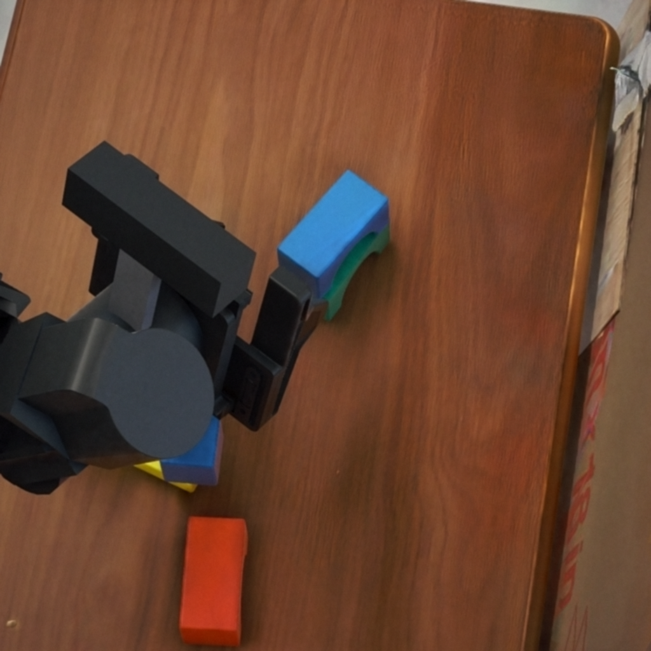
Judging by eye, the crumpled wrapper at 627,83 is 5 ft from the camera.
Along the camera's viewing axis, the blue arch block at 309,250 is 4 ft out.
From the viewpoint of this photo, the red block at 205,609 is 4 ft away.
The distance from the camera to the spot at 265,489 is 4 ft.
